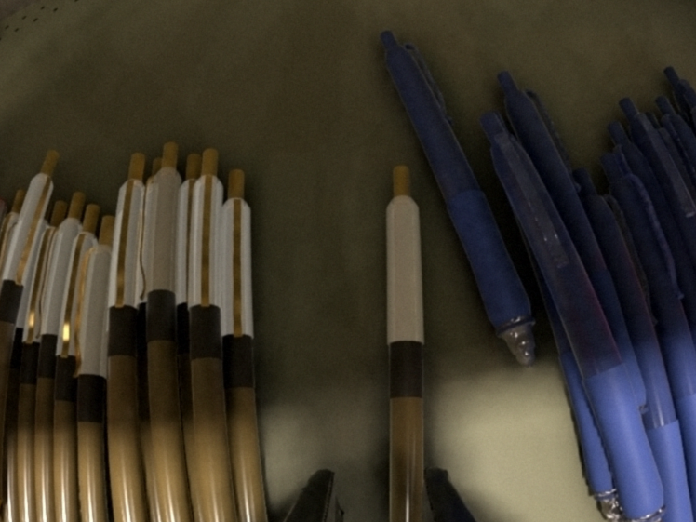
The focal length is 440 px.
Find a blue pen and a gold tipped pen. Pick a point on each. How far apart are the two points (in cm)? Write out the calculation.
Blue pen: at (506, 283), depth ≈ 11.7 cm
Gold tipped pen: at (401, 394), depth ≈ 11.0 cm
Difference in the image plane ≈ 4.1 cm
Depth difference = 11.7 - 11.0 = 0.7 cm
Distance = √(difference in the image plane² + depth difference²) = √(4.1² + 0.7²) = 4.2 cm
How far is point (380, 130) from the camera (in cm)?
15.0
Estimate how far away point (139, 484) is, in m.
0.099
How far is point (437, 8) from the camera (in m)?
0.176
